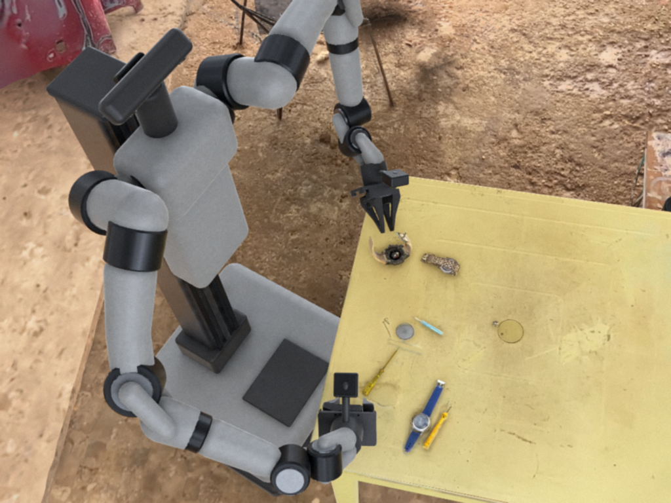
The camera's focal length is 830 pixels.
The direct distance between the brown watch at <451, 266> and the blue strap watch at <424, 421> works out to thirty-four centimetres.
Between the point at <312, 249> and the brown watch at <451, 266>, the more distant from the lens is the point at <312, 249>.
The straight-line distance between the point at <460, 223> and the point at <460, 23> is one hundred forty-eight centimetres.
The direct distance between the point at <274, 137> and the point at <624, 455> works out to one hundred sixty-eight centimetres.
The blue strap watch at <424, 421> has a depth from the camera of one hundred fifty-five centimetres.
In this image, the depth of the point at <548, 372> is roughly one hundred fifty-nine centimetres.
The segment joining the point at <548, 372> and the point at <86, 458> has a length of one hundred thirty-four centimetres.
Ranking the point at <460, 223> and the point at <624, 455> by depth, the farther comes out as the point at <460, 223>.
